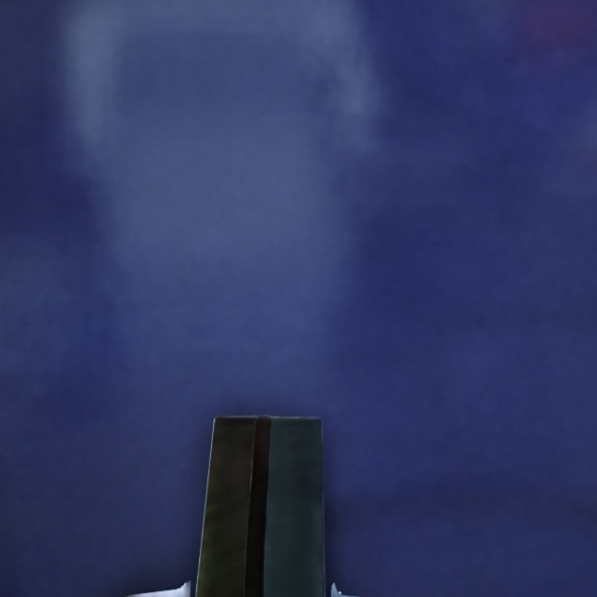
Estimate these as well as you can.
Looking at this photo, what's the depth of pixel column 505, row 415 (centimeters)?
About 15.2 cm

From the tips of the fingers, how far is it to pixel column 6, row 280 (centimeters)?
About 6.1 cm

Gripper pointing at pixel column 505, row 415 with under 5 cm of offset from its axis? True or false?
True

